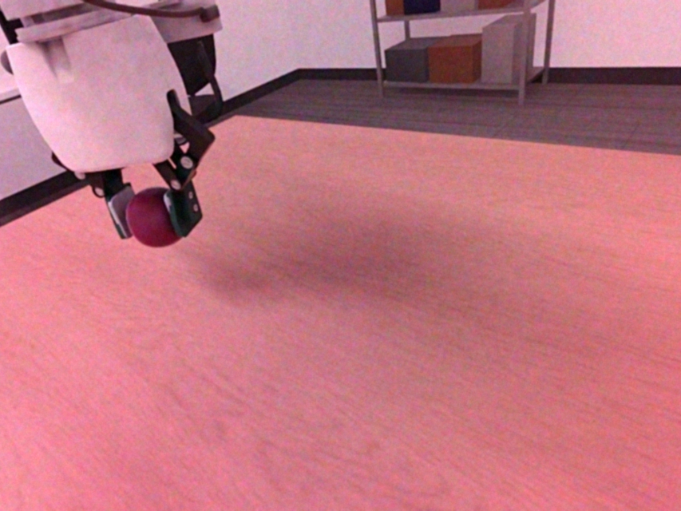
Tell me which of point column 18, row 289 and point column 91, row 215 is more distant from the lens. point column 91, row 215
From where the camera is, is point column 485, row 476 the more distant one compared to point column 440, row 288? no
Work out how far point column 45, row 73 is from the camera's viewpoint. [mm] 309 millimetres
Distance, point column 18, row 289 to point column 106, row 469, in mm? 324 millimetres
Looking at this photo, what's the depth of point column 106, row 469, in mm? 312 millimetres
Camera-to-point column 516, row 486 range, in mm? 267 millimetres
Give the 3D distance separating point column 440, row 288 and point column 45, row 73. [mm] 345 millimetres
